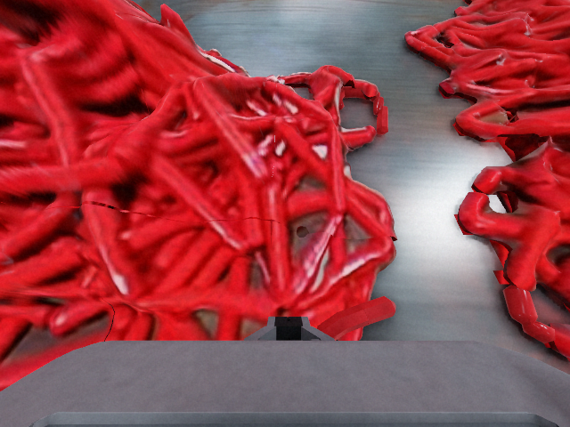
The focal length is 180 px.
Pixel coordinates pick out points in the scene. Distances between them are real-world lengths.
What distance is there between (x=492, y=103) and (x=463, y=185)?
152 mm

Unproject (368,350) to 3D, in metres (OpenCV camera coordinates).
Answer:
(0.036, 0.060, 0.081)

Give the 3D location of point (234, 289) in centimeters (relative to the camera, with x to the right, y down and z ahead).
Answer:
(-4.2, 6.4, 15.4)

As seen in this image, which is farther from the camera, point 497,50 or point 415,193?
point 497,50

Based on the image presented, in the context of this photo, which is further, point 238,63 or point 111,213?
point 238,63

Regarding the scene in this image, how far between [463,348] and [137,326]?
205mm

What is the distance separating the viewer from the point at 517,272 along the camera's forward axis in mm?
161

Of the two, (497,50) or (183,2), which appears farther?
(183,2)

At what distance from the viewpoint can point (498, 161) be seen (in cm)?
23.6

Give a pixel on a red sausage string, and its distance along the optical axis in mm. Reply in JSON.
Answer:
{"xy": [365, 316], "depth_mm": 145}

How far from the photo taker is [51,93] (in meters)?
0.12

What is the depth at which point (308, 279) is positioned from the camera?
0.486 ft

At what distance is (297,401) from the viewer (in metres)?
0.06

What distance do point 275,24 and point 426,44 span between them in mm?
312

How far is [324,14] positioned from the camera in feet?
1.44

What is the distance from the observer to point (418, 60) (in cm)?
34.5

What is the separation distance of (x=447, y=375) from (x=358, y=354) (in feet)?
0.10

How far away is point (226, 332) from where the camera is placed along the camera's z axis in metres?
0.14
